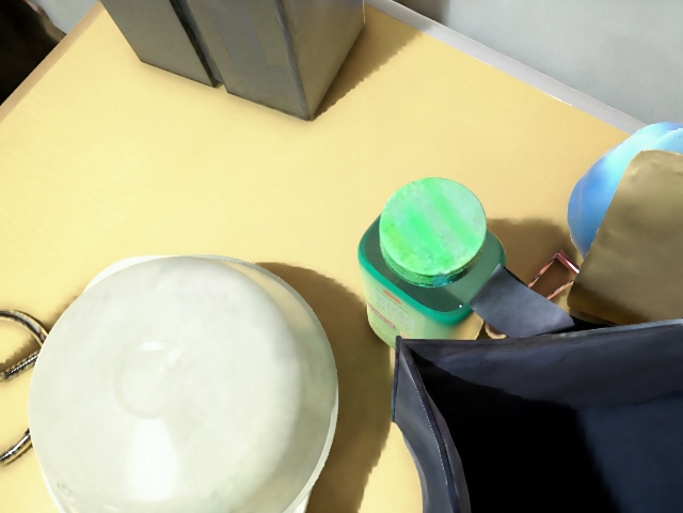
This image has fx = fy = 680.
**Question:** The surface at (264, 26) or the surface at (181, 191): which one is nearer the camera?
A) the surface at (181, 191)
B) the surface at (264, 26)
**Answer:** B)

**Question:** What depth does the camera see the surface at (9, 435) at?
A) 0.549 m
B) 0.265 m
**Answer:** A)

**Question:** Taking depth into account, what's the distance between the surface at (45, 299) and the white domed lid at (200, 413)?
A) 0.271 m
B) 0.171 m
C) 0.107 m
D) 0.068 m
**Answer:** A)

**Question:** Please determine how far apart the surface at (551, 199) and the metal paper towel holder at (3, 315) are.
A) 0.475 m
B) 0.267 m
**Answer:** A)

**Question:** Check whether the distance from the camera to the surface at (315, 394) is below 0.6 m.
A) Yes
B) No
**Answer:** A)

**Question:** Tell me if the surface at (551, 199) is beyond 0.4 m from the camera.
A) No
B) Yes
**Answer:** B)

**Question:** How far away does the metal paper towel holder at (3, 315) sit from the point where this was shot?
A) 0.310 m
B) 0.576 m
C) 1.991 m
D) 1.071 m
**Answer:** B)

